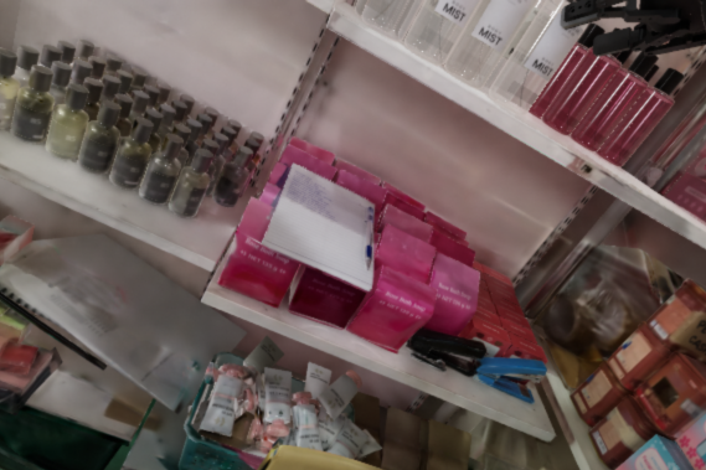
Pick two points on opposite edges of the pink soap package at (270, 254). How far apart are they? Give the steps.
True size: about 9.0 cm
Edges: (233, 239), (298, 266)
Size in pixels = sqrt((298 - 233)^2 + (266 - 239)^2) = 70 px
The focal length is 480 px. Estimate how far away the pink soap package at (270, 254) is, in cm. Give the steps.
Depth = focal length * true size / size in pixels = 480 * 9.0 / 70 = 61.7 cm
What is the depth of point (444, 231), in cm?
86.4
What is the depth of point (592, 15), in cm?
46.0
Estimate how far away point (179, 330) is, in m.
0.941
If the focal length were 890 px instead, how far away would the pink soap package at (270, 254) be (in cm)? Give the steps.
Depth = focal length * true size / size in pixels = 890 * 9.0 / 70 = 114.4 cm
